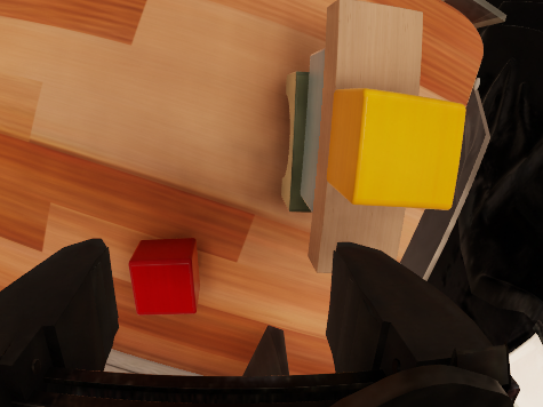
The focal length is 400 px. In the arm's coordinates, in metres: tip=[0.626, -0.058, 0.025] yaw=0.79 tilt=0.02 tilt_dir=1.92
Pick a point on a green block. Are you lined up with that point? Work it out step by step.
Green block: at (297, 97)
Going straight down, the gripper lands at: (224, 185)
Error right in the image ~ 0.031 m
Error up in the image ~ 0.044 m
Image right, in the arm's axes = (cos(yaw), sin(yaw)) = (cos(0.79), sin(0.79)) = (0.704, 0.710)
Image up, in the arm's axes = (-sin(yaw), cos(yaw)) = (-0.710, 0.704)
Move = error right * image right + error up * image up = 0.031 * (0.704, 0.710) + 0.044 * (-0.710, 0.704) = (-0.009, 0.053) m
New position = tip + move = (0.626, -0.058) + (-0.009, 0.053) = (0.617, -0.005) m
Length of the move = sqrt((-0.009)**2 + 0.053**2) = 0.054 m
Lined up (within 0.02 m)? 0.054 >= 0.02, so no
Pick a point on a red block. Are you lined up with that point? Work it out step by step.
Red block: at (172, 268)
Going straight down, the gripper lands at: (224, 185)
Error right in the image ~ -0.023 m
Error up in the image ~ -0.031 m
Image right, in the arm's axes = (cos(yaw), sin(yaw)) = (cos(0.79), sin(0.79)) = (0.704, 0.710)
Image up, in the arm's axes = (-sin(yaw), cos(yaw)) = (-0.710, 0.704)
Move = error right * image right + error up * image up = -0.023 * (0.704, 0.710) + (-0.031) * (-0.710, 0.704) = (0.006, -0.038) m
New position = tip + move = (0.626, -0.058) + (0.006, -0.038) = (0.632, -0.096) m
Length of the move = sqrt(0.006**2 + (-0.038)**2) = 0.038 m
Lined up (within 0.02 m)? 0.038 >= 0.02, so no
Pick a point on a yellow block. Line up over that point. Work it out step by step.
Yellow block: at (382, 168)
Going straight down, the gripper lands at: (224, 185)
Error right in the image ~ 0.040 m
Error up in the image ~ 0.029 m
Image right, in the arm's axes = (cos(yaw), sin(yaw)) = (cos(0.79), sin(0.79)) = (0.704, 0.710)
Image up, in the arm's axes = (-sin(yaw), cos(yaw)) = (-0.710, 0.704)
Move = error right * image right + error up * image up = 0.040 * (0.704, 0.710) + 0.029 * (-0.710, 0.704) = (0.008, 0.049) m
New position = tip + move = (0.626, -0.058) + (0.008, 0.049) = (0.634, -0.009) m
Length of the move = sqrt(0.008**2 + 0.049**2) = 0.050 m
Lined up already (within 0.02 m)? 0.050 >= 0.02, so no
